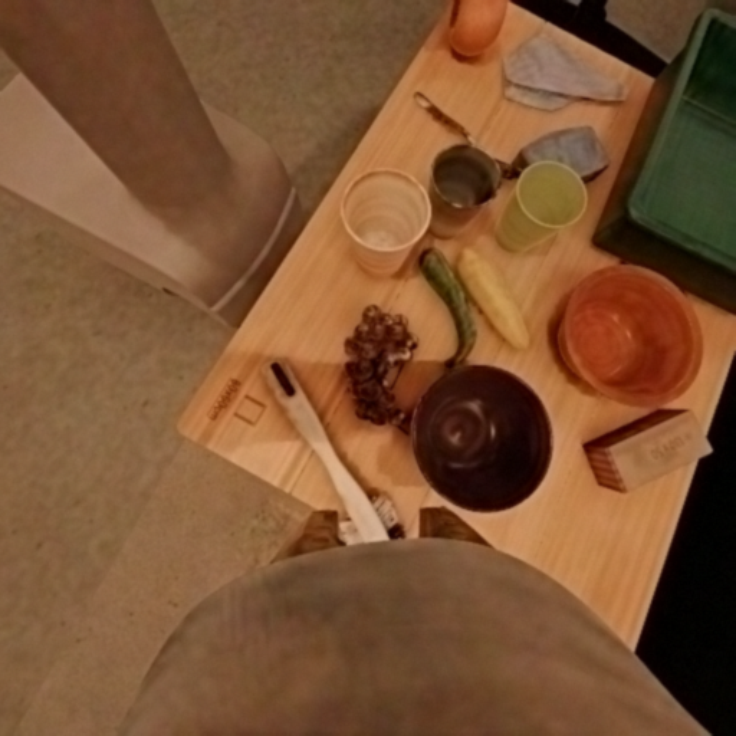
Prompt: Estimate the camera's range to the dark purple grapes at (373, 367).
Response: approximately 335 millimetres

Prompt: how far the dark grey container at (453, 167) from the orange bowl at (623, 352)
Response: approximately 324 millimetres

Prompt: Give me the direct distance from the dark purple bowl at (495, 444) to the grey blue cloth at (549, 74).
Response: approximately 546 millimetres

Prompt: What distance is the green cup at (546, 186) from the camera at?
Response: approximately 341 millimetres

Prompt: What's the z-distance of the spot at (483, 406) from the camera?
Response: approximately 345 millimetres

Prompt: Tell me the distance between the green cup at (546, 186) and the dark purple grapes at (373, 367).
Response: approximately 305 millimetres

